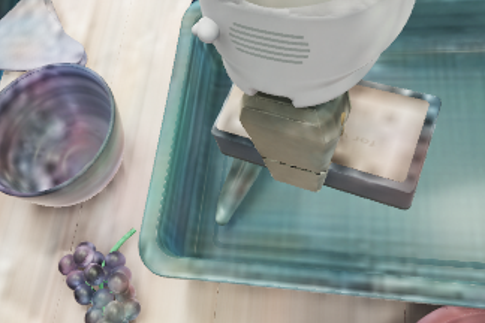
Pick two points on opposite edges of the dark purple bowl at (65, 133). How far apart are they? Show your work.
Physical size ≈ 14.0 cm
Opposite edges: (49, 64), (49, 206)
Size in pixels = 206 − 64 = 142 px
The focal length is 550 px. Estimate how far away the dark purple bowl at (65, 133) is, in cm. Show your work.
Distance from the camera = focal length × physical size / size in pixels = 550 × 14.0 / 142 = 54.2 cm
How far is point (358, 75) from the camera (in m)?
0.221
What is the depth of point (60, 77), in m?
0.544
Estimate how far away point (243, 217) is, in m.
0.496
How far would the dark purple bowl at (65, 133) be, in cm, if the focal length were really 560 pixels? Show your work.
Distance from the camera = focal length × physical size / size in pixels = 560 × 14.0 / 142 = 55.2 cm
